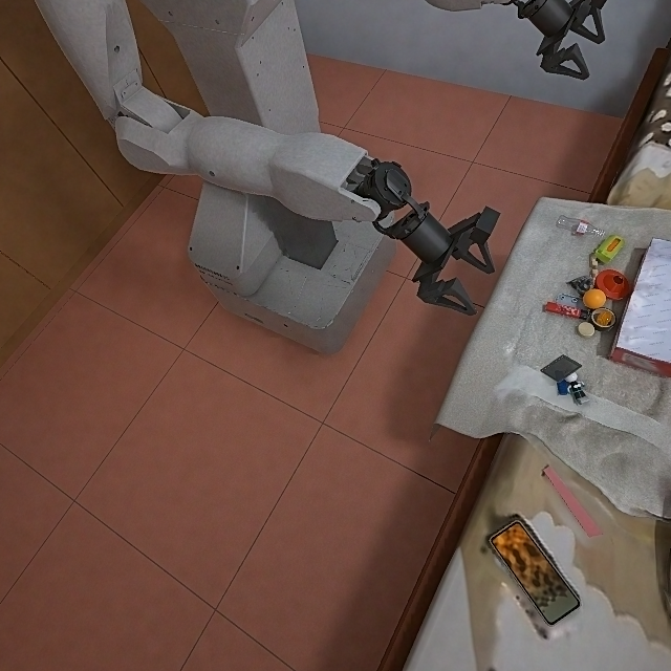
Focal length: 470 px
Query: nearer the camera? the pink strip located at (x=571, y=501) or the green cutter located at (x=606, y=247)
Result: pink strip
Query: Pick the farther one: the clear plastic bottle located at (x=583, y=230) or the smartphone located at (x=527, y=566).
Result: clear plastic bottle
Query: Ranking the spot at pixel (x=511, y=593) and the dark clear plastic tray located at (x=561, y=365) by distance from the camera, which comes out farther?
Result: dark clear plastic tray located at (x=561, y=365)
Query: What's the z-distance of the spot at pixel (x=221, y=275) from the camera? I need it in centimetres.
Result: 138.4
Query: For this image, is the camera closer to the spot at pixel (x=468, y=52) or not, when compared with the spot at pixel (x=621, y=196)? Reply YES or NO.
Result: NO.
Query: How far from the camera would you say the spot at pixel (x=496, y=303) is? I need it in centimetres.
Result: 103.3
